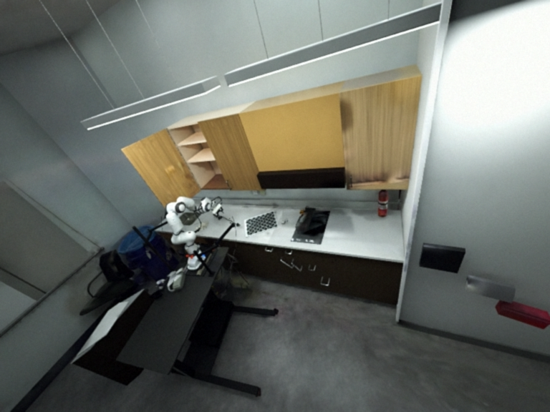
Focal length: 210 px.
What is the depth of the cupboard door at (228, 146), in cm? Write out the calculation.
True size ≈ 74.6 cm
Endpoints: (217, 117), (244, 190)
Size in the image = √((244 − 217)² + (190 − 117)²) = 78 px
Depth = focal length × true size / size in the image = 210 × 74.6 / 78 = 200.8 cm
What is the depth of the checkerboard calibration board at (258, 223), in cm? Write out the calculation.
True size ≈ 38.2 cm
Endpoints: (245, 228), (275, 219)
Size in the image = √((275 − 245)² + (228 − 219)²) = 31 px
Depth = focal length × true size / size in the image = 210 × 38.2 / 31 = 258.8 cm
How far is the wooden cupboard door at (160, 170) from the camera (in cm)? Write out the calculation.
True size ≈ 44.9 cm
Endpoints: (144, 180), (182, 158)
Size in the image = √((182 − 144)² + (180 − 158)²) = 44 px
Depth = focal length × true size / size in the image = 210 × 44.9 / 44 = 214.3 cm
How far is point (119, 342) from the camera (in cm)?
216.9
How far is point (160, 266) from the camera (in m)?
3.219
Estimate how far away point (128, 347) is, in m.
1.796
